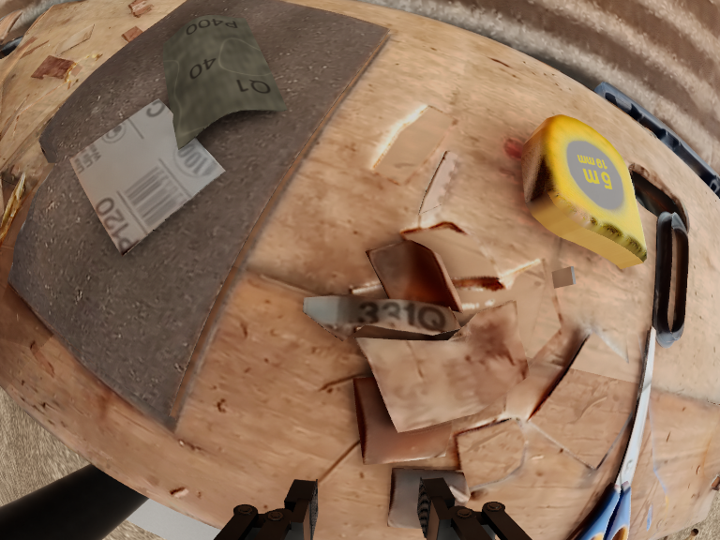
**Question:** How far in front of the end effector tip, along its axis, is the yellow tape measure? Give it in meters. Return JSON.
**Answer:** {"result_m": 0.019}

**Question:** How far in front of the end effector tip, along its axis, is the narrow grey strip? Give it in meters. Return JSON.
**Answer:** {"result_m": 0.035}

**Question:** How far in front of the end effector tip, along its axis, is the large dark sandpaper sheet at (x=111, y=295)? Give it in meters. Return JSON.
**Answer:** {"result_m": 0.025}

**Question:** How far in front of the end effector tip, along its axis, is the dark reddish-brown scrap at (x=397, y=268)? Give it in meters. Return JSON.
**Answer:** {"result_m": 0.040}

**Question:** How far in front of the end effector tip, along its axis, is the point at (x=421, y=272)? Give it in meters. Return JSON.
**Answer:** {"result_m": 0.038}

**Question:** How far in front of the end effector tip, along its axis, is the point at (x=134, y=288)? Give it in meters. Return JSON.
**Answer:** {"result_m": 0.027}

**Question:** how far ahead of the gripper tips is the point at (x=187, y=200) along its axis
Give it in meters. Return JSON.
**Answer:** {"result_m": 0.030}

**Question:** Within 0.05 metres, is the end effector aimed at the narrow grey strip? Return JSON.
**Answer:** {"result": false}

